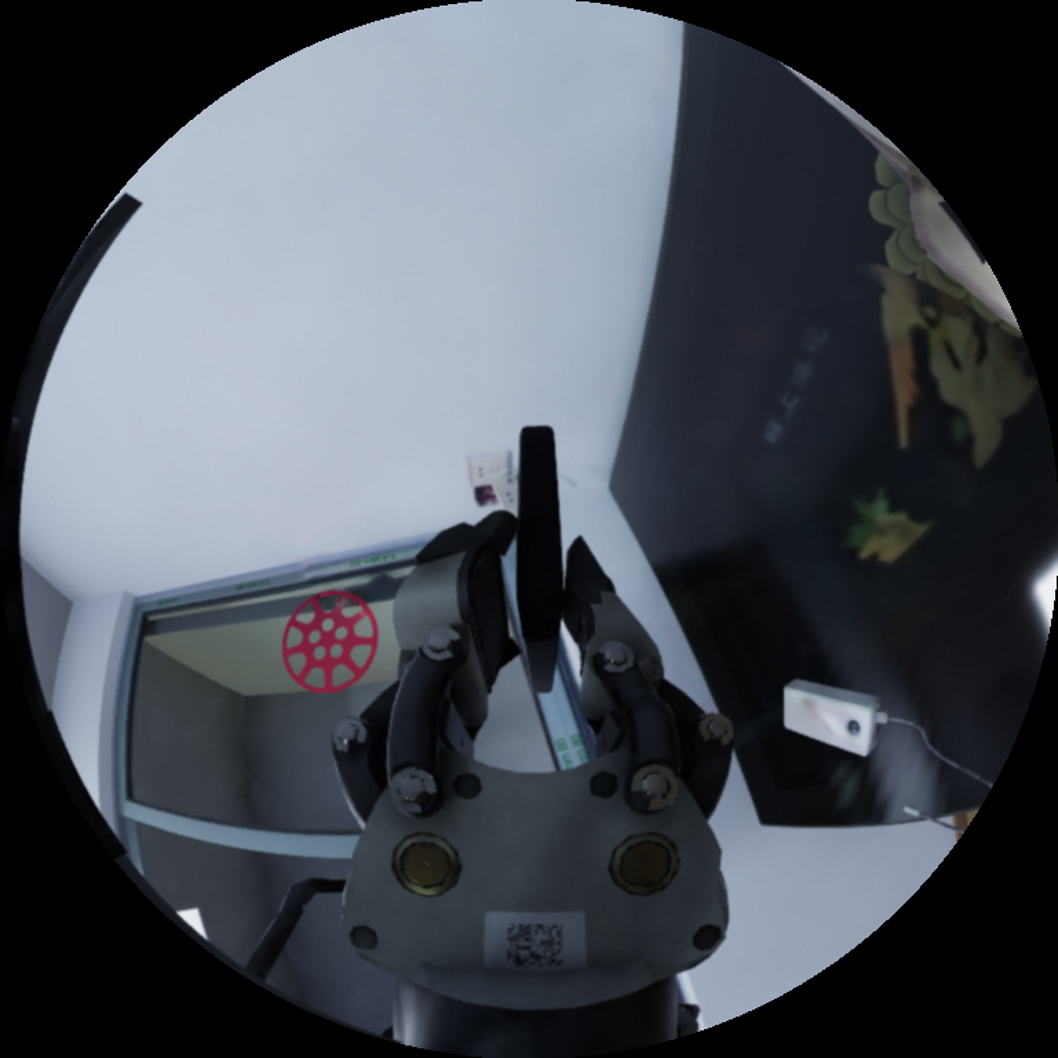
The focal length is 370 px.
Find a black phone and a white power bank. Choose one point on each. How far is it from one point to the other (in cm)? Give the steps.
Black phone: at (540, 652), depth ≈ 14.5 cm
White power bank: at (814, 715), depth ≈ 31.7 cm
Offset across the image ≈ 39.8 cm
Depth offset = 31.7 − 14.5 = 17.2 cm
Distance = √(offset across the image² + depth offset²) = √(39.8² + 17.2²) = 43.4 cm
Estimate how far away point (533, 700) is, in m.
0.67
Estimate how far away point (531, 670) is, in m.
0.17
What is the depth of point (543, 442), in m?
0.14
